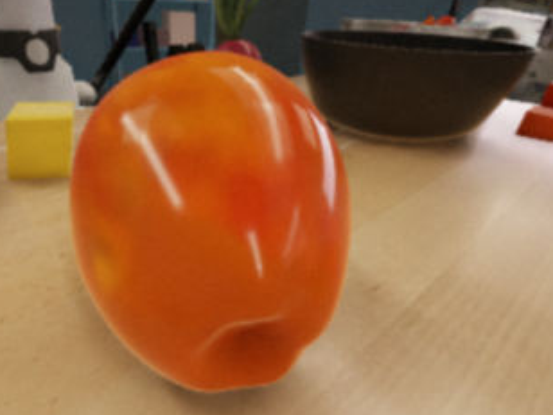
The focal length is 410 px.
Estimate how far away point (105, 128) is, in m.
0.093
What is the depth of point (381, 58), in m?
0.267
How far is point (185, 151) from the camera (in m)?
0.083
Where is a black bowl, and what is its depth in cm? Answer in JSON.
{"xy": [361, 97], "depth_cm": 29.1}
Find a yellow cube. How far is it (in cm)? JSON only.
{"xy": [42, 132], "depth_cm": 21.7}
